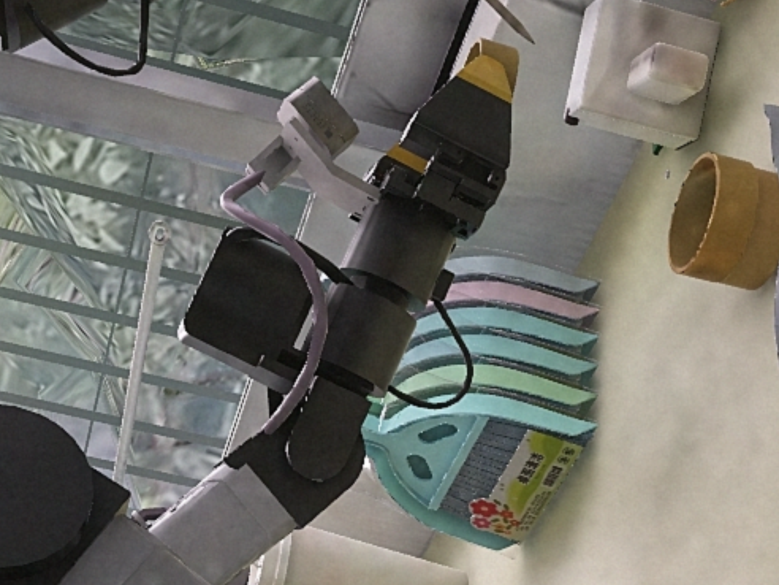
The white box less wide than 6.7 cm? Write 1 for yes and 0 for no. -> 0
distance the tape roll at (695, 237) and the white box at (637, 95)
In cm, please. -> roughly 15.7 cm
